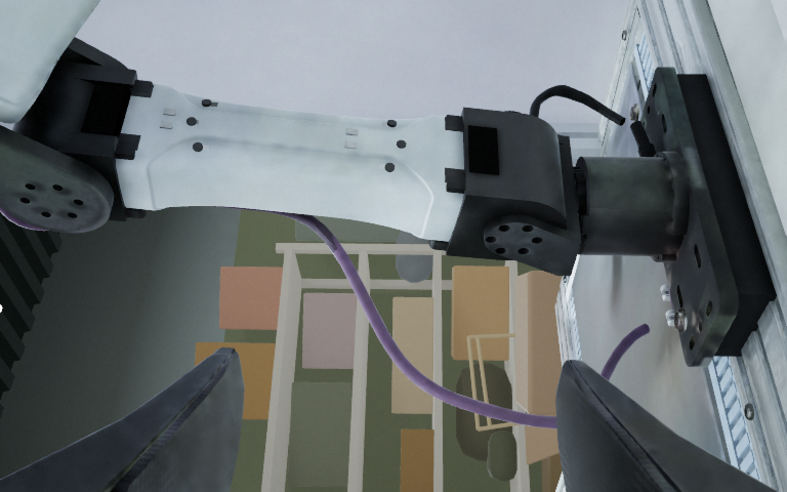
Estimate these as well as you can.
(1) Along the approach direction, how far must the gripper still advance to reach the surface at (137, 117)? Round it. Answer in a sentence.
Solution: Depth-wise, along the approach, the surface at (137, 117) lies in front of the fingers by 11 in.
(2) If we only count the gripper's forward direction, how far is the surface at (785, 309) from the fingertips? Round it. Answer in a sentence.
Solution: Projected onto the approach axis, the distance from the fingertips to the surface at (785, 309) comes to 7 in.
(3) How far forward of the tool tip is the surface at (534, 212), along the tool axis? Round it. Answer in a sentence.
Solution: The forward offset of the surface at (534, 212) from the gripper's fingertips along the approach axis is 10 in.
(4) Where does the surface at (137, 117) sit laterally compared with the fingertips? Round it. Answer in a sentence.
Solution: Measured left/right from the fingertips, the surface at (137, 117) sits 6 in left.
